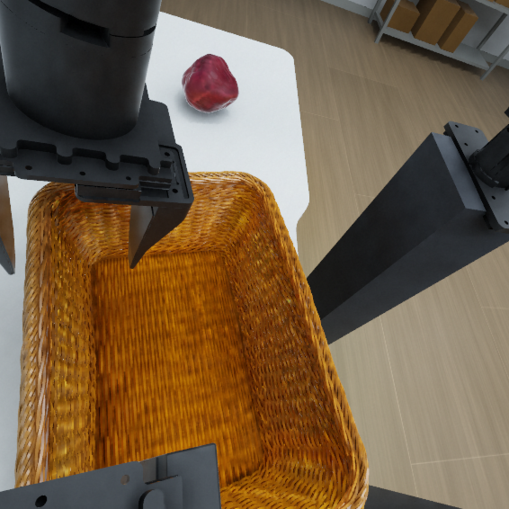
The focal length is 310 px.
Q1. From this photo, how wide is the dark red apple?
A1. 7.5 cm

Q2. From where this photo was taken, how far away is the dark red apple?
A2. 42.0 cm

